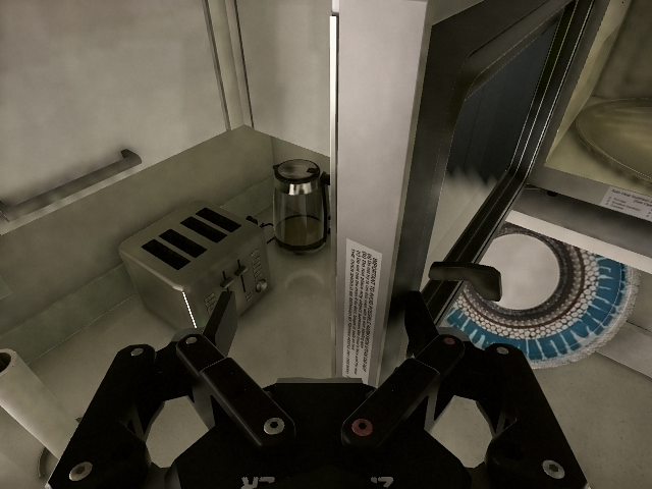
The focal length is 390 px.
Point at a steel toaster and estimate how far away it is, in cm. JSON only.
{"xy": [208, 249], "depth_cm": 91.1}
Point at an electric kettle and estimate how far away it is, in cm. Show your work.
Pixel: (300, 176)
Endpoints: (300, 159), (302, 250)
Size in pixels = sqrt((302 - 300)^2 + (250 - 159)^2) = 91 px
True size: about 26.9 cm
Distance = focal length * true size / size in pixels = 390 * 26.9 / 91 = 115.3 cm
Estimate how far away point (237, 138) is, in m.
1.158
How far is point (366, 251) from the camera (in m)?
0.151
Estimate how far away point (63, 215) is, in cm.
85.2
